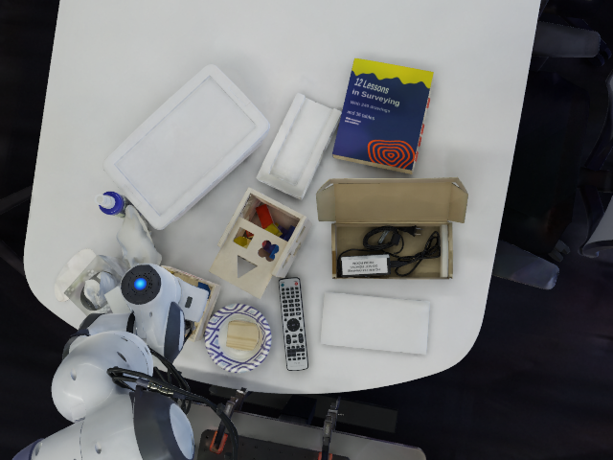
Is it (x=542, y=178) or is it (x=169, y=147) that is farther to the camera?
(x=542, y=178)

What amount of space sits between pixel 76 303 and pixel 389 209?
2.293ft

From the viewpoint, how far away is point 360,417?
6.943 feet

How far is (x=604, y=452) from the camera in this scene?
2108 mm

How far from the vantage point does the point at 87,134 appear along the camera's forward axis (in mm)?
1593

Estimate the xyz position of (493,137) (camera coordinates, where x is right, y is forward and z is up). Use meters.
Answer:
(0.421, 1.493, 0.208)

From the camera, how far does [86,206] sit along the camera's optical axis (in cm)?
157.6

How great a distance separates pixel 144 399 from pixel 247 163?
844 millimetres

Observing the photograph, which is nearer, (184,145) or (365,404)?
(184,145)

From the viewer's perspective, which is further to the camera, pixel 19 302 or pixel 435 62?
pixel 19 302

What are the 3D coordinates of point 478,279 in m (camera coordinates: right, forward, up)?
(0.379, 1.467, -0.109)

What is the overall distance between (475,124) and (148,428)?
1046 mm

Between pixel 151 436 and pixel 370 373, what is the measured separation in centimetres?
79.8

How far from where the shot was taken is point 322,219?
57.10 inches

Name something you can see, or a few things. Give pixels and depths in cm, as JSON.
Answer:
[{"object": "white rectangular slab", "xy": [379, 315], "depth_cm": 147.3}, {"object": "cardboard box", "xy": [402, 202], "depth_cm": 140.8}, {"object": "patterned paper plate", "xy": [240, 359], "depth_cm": 149.7}, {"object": "wooden shape sorter", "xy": [260, 284], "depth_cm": 138.4}, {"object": "silver black remote", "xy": [293, 288], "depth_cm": 148.4}]

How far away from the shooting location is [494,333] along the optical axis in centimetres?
217.8

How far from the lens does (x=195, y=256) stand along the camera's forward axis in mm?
1537

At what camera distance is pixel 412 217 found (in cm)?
143.9
